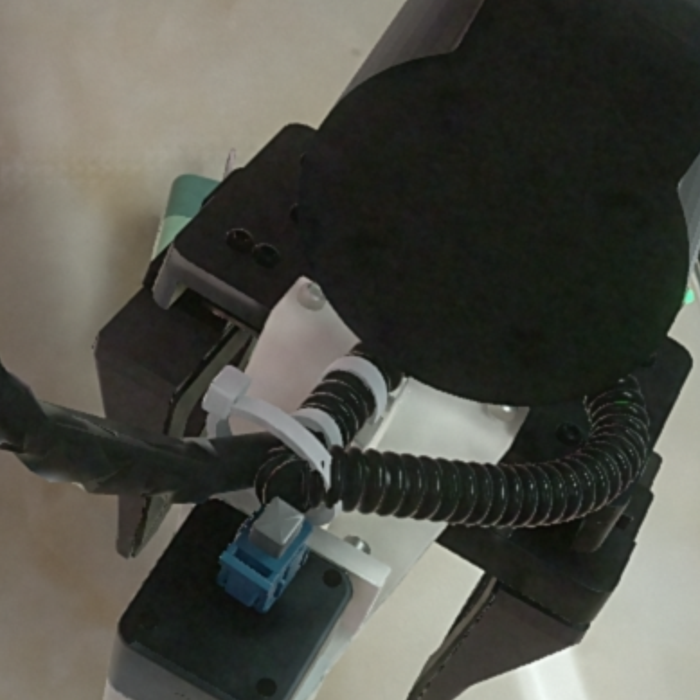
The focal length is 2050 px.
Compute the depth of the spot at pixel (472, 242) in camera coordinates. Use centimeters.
29.2 centimeters.

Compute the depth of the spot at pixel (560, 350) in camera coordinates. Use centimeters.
29.7 centimeters.

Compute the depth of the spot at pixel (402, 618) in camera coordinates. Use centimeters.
53.9 centimeters.

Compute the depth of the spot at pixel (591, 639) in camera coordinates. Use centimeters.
54.9 centimeters.

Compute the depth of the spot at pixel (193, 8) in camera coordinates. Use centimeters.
59.3 centimeters.

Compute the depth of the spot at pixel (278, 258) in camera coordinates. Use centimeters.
40.4 centimeters.

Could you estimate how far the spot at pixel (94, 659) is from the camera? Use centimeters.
51.5 centimeters.

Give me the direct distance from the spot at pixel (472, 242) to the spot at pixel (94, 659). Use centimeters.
25.5 centimeters.

